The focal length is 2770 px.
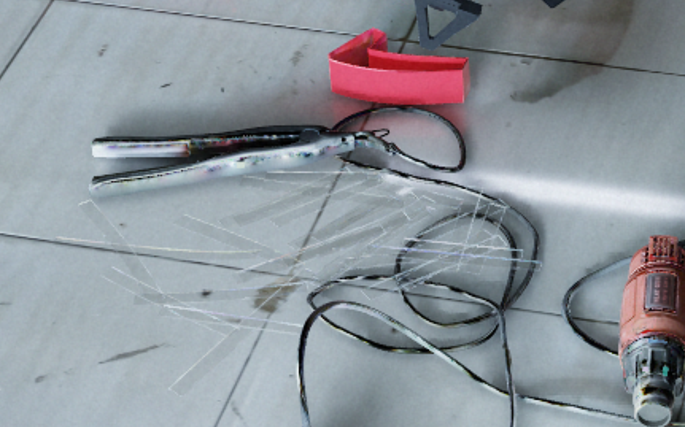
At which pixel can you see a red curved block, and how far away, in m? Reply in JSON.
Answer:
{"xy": [374, 69], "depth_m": 2.790}

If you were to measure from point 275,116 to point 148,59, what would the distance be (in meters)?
0.176

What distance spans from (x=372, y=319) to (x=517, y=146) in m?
0.292

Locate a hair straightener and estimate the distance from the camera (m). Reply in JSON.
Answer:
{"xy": [297, 153], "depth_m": 2.717}

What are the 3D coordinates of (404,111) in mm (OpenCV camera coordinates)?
(63, -103, 2797)

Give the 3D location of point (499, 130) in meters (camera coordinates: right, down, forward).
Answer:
(0.157, -0.082, 2.764)

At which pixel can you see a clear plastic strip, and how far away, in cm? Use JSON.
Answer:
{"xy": [112, 276], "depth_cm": 261.4}

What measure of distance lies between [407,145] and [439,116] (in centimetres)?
5.0

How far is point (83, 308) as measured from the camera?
2.588 metres

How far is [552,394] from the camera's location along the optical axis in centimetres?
245.3

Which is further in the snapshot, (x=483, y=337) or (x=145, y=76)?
(x=145, y=76)

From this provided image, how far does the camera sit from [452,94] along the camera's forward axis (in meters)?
2.798

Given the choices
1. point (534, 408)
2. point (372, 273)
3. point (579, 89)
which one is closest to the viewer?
point (534, 408)

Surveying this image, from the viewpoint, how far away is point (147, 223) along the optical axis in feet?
8.805

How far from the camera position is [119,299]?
2.596m

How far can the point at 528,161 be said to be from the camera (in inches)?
107.17

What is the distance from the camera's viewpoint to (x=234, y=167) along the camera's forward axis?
2.719 metres

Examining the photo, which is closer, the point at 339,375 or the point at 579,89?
the point at 339,375

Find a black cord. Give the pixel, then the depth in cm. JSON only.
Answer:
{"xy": [526, 280], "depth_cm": 257.0}

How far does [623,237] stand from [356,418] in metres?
0.346

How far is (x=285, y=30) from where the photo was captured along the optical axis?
115.23 inches
